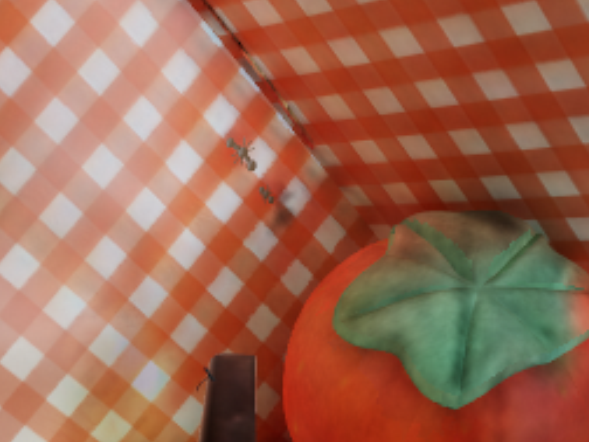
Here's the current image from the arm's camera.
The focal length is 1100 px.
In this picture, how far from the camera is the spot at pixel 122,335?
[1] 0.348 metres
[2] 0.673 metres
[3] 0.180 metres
[3] 0.180 metres
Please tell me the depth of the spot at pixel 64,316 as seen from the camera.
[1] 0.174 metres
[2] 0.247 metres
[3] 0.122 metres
[1] 0.174 metres
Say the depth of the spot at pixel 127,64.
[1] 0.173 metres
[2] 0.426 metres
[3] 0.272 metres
[1] 0.173 metres
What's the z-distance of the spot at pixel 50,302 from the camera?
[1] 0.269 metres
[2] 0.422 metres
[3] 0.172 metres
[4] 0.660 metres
[3] 0.172 metres
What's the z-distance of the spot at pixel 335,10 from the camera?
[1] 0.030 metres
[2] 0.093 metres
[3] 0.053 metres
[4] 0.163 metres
[4] 0.163 metres
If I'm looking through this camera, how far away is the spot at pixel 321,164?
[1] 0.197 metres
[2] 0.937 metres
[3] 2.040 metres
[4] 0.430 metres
[1] 0.197 metres
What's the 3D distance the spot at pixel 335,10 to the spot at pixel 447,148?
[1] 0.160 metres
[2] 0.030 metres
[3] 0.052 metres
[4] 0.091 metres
[2] 0.030 metres
